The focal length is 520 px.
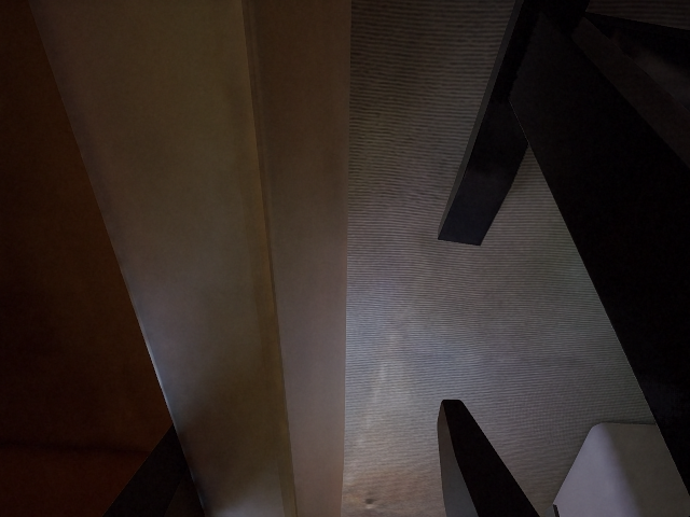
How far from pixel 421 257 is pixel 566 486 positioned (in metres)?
0.881

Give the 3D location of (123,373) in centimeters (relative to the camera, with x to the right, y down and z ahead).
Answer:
(-15.1, 7.8, 35.1)

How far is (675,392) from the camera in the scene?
252mm

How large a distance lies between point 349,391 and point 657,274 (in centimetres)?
100.6

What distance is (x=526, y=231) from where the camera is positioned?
91.3 cm

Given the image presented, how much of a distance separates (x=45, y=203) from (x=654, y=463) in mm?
1321

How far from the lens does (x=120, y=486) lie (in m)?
0.390

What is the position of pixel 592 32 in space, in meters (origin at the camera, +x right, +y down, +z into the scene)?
(0.244, -0.223, 0.509)

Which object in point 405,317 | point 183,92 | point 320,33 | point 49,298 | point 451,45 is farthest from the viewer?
point 405,317

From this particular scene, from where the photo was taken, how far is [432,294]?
1.019m

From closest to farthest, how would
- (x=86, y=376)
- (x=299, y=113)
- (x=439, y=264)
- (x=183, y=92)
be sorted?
(x=183, y=92) → (x=299, y=113) → (x=86, y=376) → (x=439, y=264)

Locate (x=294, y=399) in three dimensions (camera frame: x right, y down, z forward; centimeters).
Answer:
(-0.8, 2.3, 8.4)

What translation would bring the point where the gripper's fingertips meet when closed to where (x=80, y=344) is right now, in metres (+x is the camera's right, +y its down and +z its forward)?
(-0.168, 0.022, 0.222)

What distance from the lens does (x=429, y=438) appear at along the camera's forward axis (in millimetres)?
1332

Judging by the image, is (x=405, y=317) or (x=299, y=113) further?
(x=405, y=317)

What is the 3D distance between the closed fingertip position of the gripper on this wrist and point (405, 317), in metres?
0.962

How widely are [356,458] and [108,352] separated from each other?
1.189 metres

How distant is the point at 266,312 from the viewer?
6.2cm

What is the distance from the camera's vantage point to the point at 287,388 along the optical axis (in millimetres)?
74

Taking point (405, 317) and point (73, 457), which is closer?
point (73, 457)

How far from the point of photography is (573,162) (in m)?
0.403

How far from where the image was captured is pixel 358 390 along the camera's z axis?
1.221 m

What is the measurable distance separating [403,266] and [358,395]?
16.25 inches

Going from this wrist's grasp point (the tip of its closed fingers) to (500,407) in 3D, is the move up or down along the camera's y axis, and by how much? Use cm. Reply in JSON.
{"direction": "down", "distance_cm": 32.4}

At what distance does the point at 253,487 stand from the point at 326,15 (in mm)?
94

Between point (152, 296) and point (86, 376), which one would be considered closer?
point (152, 296)

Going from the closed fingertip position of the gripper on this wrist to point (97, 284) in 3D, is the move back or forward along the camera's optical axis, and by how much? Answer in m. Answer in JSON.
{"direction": "forward", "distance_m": 0.188}
